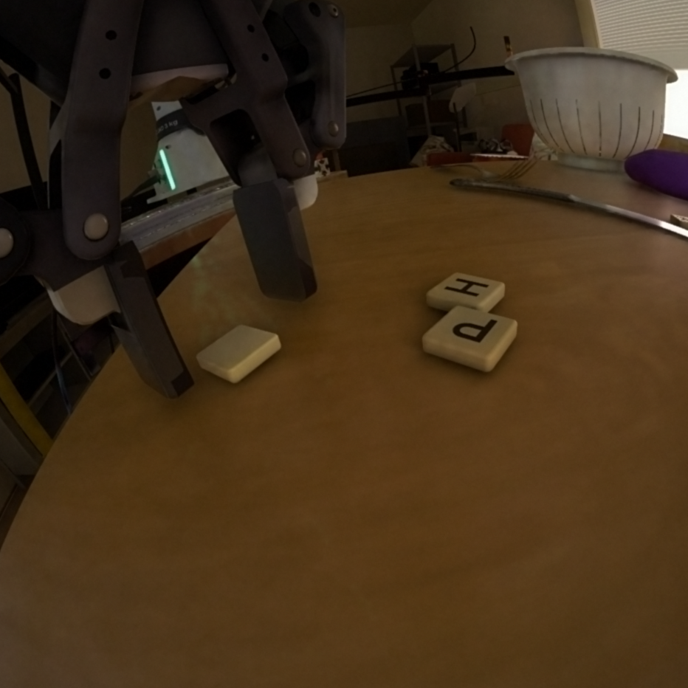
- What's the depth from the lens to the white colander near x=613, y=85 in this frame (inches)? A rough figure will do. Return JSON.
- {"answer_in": 10}
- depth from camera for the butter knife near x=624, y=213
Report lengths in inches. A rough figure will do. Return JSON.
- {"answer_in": 6}
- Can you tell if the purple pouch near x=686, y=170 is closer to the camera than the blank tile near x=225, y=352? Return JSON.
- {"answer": false}
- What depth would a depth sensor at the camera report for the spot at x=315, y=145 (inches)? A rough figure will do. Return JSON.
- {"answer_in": 4}
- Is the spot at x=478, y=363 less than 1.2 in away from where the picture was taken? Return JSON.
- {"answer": false}
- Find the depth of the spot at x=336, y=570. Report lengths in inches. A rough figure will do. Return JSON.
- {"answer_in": 2}
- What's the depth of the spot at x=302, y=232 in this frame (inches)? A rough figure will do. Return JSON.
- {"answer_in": 4}
